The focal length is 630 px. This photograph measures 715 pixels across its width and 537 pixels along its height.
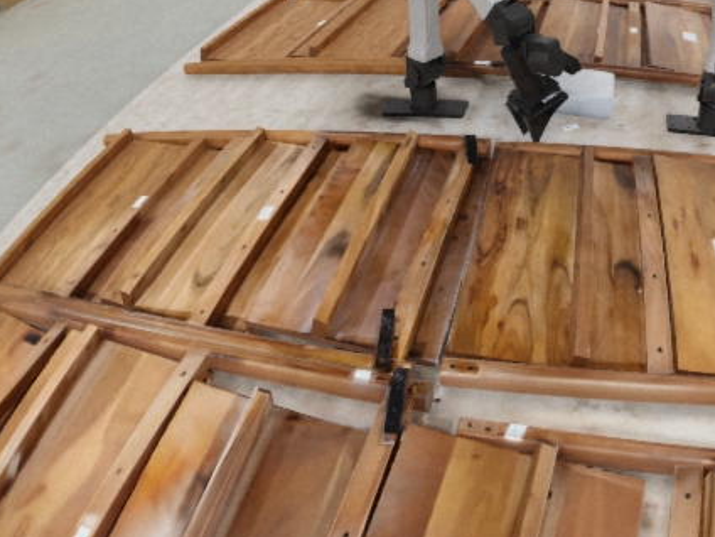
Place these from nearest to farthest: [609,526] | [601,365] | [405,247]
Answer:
[609,526]
[601,365]
[405,247]

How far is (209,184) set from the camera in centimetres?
123.2

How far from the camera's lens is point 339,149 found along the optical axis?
53.14 inches

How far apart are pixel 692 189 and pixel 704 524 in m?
0.644

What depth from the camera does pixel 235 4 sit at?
98.57 inches

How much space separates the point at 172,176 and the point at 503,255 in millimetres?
784

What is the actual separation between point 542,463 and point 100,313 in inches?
30.81

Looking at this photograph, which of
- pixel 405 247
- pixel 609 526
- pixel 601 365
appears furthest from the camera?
pixel 405 247

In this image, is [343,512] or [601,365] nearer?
[343,512]

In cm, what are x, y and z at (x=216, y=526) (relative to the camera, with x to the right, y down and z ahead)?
(-18.2, 31.0, 71.7)

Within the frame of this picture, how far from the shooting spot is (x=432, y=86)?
1385 mm

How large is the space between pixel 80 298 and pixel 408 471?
758 millimetres

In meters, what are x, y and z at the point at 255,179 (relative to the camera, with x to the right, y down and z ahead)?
(-0.215, -0.183, 1.293)

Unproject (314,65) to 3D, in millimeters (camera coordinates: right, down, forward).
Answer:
(-132, -563, 1689)

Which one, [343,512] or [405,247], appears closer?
[343,512]

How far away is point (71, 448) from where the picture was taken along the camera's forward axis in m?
0.852

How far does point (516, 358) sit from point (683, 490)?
0.286 meters

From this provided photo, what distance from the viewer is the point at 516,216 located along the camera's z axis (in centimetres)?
103.3

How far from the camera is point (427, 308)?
0.949m

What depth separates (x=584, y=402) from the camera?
785mm

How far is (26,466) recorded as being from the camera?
83.2 centimetres

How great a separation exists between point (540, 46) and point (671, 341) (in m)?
0.575
